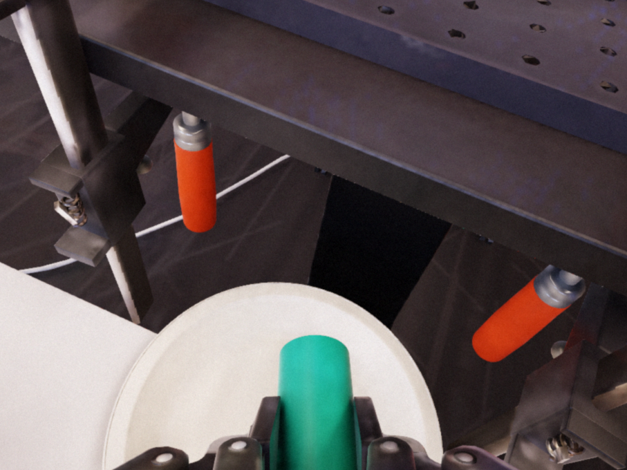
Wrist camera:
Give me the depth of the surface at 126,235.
Close to 21.1 cm.

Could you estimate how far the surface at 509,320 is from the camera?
23.7 cm, roughly.

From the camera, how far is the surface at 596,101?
I'd say 13.1 cm.

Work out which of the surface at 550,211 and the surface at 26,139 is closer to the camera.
The surface at 550,211 is the nearer one.

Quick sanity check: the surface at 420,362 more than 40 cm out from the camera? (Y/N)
Y

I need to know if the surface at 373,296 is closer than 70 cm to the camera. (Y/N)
Y

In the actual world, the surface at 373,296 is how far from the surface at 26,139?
About 136.5 cm, straight-line.

